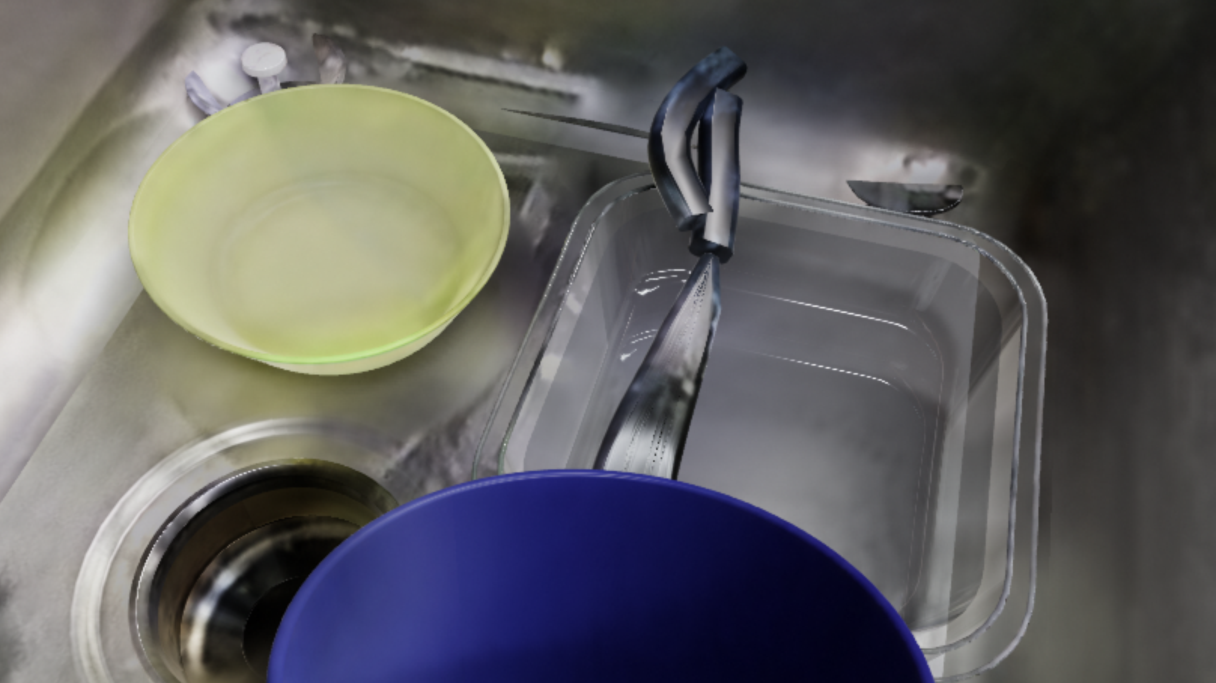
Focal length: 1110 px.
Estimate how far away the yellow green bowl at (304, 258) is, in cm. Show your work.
Real size ≈ 12.7 cm
Edge pixels: (127, 229), (508, 229)
Size in pixels = 508 − 127 = 381 px
Depth = focal length × real size ÷ size in pixels = 1110 × 12.7 ÷ 381 = 37.0 cm
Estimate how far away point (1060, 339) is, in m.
0.38
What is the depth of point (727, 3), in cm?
41.8
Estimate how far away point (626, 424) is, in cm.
28.5
